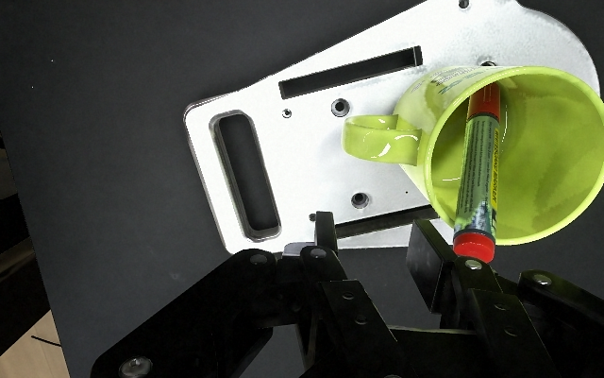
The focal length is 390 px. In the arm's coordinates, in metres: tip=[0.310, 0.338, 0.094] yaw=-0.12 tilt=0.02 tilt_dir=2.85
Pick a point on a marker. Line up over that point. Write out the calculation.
Marker: at (481, 214)
Spot straight below the gripper: (346, 166)
Offset right in the picture ≈ 0.050 m
Offset up in the picture ≈ 0.010 m, after correcting for the viewing angle (in raw pixels, the point is below the landing spot)
Picture right, in the arm's axes = (cos(yaw), sin(yaw)) = (cos(-0.12), sin(-0.12)) = (0.993, -0.120)
Picture up, in the arm's axes = (-sin(yaw), cos(yaw)) = (0.120, 0.993)
Move = offset right × picture right + offset up × picture up = 0.050 × (0.993, -0.120) + 0.010 × (0.120, 0.993) = (0.051, 0.004) m
Goal = tip + move = (0.310, 0.338) + (0.051, 0.004) = (0.361, 0.342) m
Distance to move = √(0.051² + 0.004²) = 0.051 m
Lined up already (within 0.02 m)? 0.051 ≥ 0.02, so no
